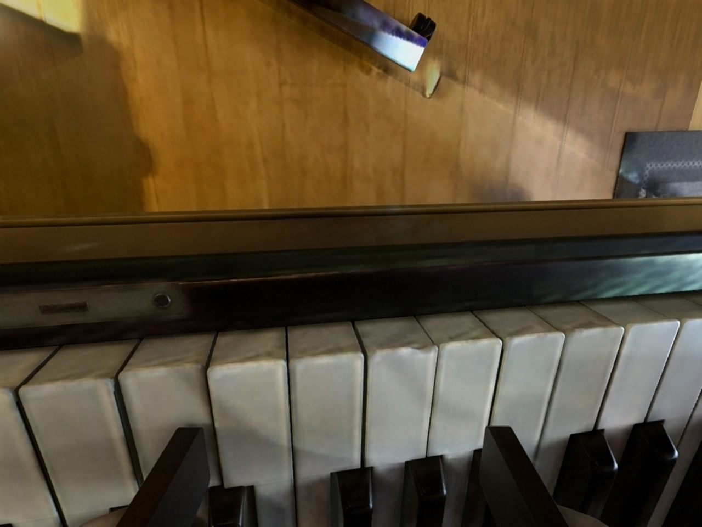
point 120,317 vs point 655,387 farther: Point 655,387.
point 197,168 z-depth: 779mm.
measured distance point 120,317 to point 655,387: 197mm.
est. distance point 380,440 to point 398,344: 35mm.
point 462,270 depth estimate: 132mm.
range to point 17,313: 109mm.
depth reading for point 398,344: 119mm.
